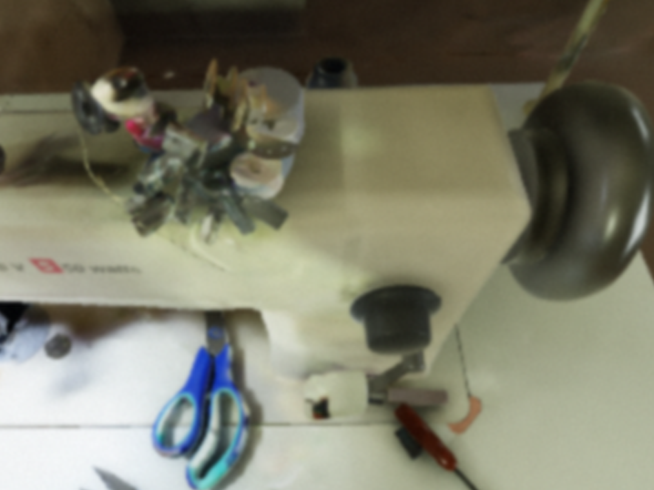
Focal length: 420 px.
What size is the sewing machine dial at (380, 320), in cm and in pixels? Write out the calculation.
Real size ≈ 4.7 cm
Edge pixels: (352, 320), (430, 320)
Size in the image = 430 − 352 = 78 px
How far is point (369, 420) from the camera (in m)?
0.360
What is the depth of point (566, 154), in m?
0.206
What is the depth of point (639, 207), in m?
0.182
